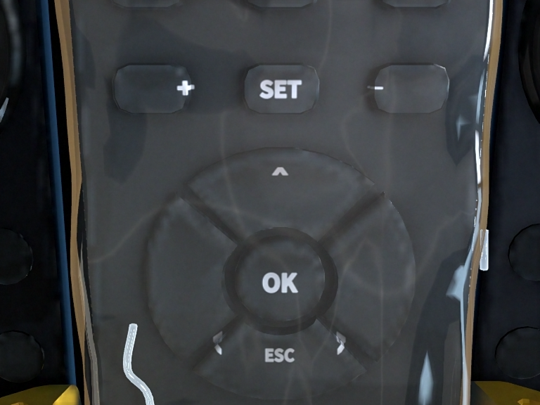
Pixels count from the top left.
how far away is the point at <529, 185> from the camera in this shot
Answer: Roughly 87 mm.
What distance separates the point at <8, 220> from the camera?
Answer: Roughly 87 mm.
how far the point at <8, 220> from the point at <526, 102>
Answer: Roughly 76 mm.
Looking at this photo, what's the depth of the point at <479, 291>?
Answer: Roughly 92 mm.
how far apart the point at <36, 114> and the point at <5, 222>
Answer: Roughly 17 mm.
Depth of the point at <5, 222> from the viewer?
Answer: Roughly 87 mm.
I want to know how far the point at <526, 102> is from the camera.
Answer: Roughly 84 mm.
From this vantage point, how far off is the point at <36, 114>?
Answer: Roughly 83 mm.
